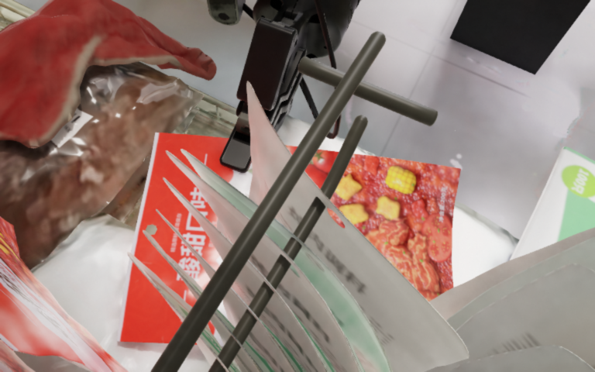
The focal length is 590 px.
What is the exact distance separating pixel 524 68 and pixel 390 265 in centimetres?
76.6

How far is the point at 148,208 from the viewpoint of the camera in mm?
414

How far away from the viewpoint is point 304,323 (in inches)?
7.81

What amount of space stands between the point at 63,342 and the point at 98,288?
0.750ft

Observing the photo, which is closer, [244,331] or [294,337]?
[244,331]

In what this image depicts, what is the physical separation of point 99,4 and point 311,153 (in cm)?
41.1

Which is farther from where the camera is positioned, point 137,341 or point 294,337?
point 137,341

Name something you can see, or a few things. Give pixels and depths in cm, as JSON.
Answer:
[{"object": "hook rack", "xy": [368, 52], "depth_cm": 14.1}]

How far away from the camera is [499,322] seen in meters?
0.21

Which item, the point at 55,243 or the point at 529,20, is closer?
the point at 55,243

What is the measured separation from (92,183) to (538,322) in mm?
366

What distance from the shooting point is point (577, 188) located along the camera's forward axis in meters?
0.38

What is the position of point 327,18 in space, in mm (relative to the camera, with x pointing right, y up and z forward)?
(22, 126, 445)

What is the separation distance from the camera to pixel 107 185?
0.47 metres

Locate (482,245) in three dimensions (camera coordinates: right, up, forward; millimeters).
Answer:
(149, -48, 476)

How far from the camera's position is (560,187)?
37.7 centimetres

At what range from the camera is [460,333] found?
0.756 ft

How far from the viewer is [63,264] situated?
1.338 feet
